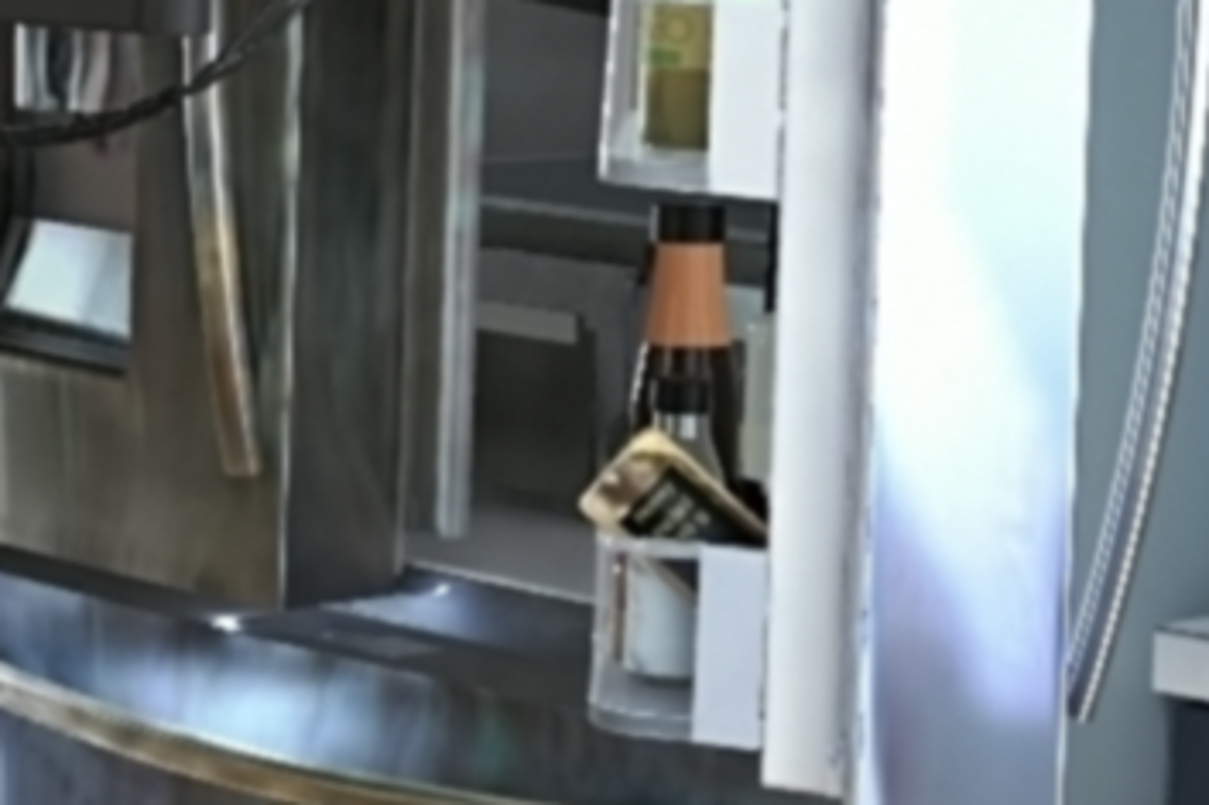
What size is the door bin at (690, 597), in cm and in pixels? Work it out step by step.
Real span ≈ 9.7 cm
Opposite edges: (674, 739), (683, 545)
Span in the image = √((683 − 674)² + (739 − 545)²) = 194 px
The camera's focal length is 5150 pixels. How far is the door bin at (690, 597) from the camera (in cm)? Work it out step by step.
Depth = focal length × real span / span in the image = 5150 × 9.7 / 194 = 257.5 cm
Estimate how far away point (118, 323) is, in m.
3.425
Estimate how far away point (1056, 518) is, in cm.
247.4
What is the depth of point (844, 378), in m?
2.518
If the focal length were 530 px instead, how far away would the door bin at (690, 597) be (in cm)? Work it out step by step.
Depth = focal length × real span / span in the image = 530 × 9.7 / 194 = 26.5 cm
